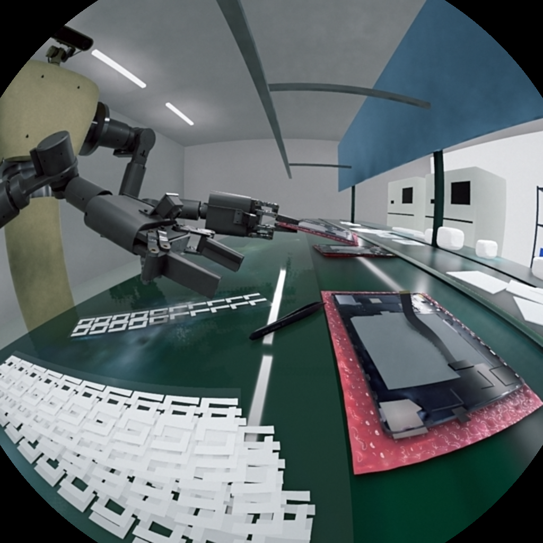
1. distance point (255, 431) and the white perforated strips at pixel (188, 417)
I need it in inches.
1.7 inches
2. The white perforated strips at pixel (188, 417) — depth? I need it in inches.
4.5 inches
3. I need the actual distance from point (106, 387) to point (349, 463), not the on-screen one. I need it in inches.
7.1 inches
4. Need to know the nearer one: point (255, 431) or the black tweezers at pixel (317, 306).
point (255, 431)
5. I'd like the distance from the camera to point (176, 421). I need it in inches.
4.3 inches
6. In this image, is point (146, 396) over 3 inches away from the camera?
yes
7. Out of point (349, 463) and point (32, 305), which one is the farther away?
point (32, 305)
8. Tell me the distance from the viewpoint to point (469, 400). I need it in inches.
4.0 inches
